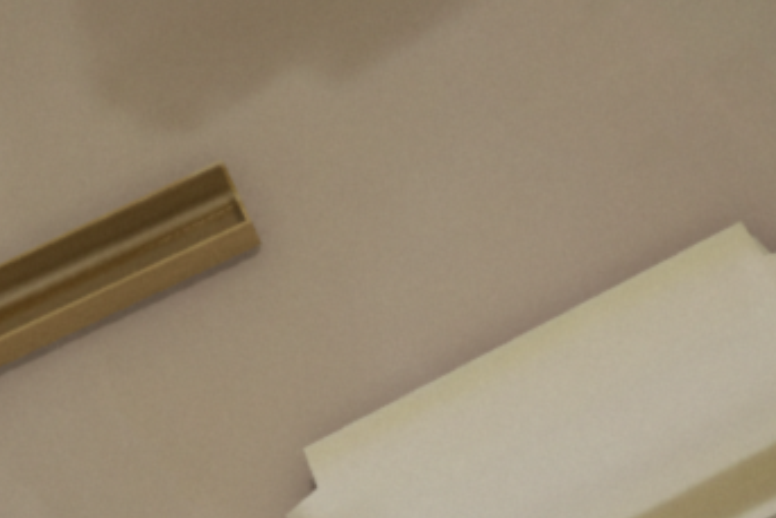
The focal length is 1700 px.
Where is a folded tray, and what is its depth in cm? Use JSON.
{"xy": [78, 268], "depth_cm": 49.9}
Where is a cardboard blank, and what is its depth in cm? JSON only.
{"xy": [654, 476], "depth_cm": 44.2}
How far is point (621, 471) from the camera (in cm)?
44.7
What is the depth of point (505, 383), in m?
0.457
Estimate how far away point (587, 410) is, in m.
0.454
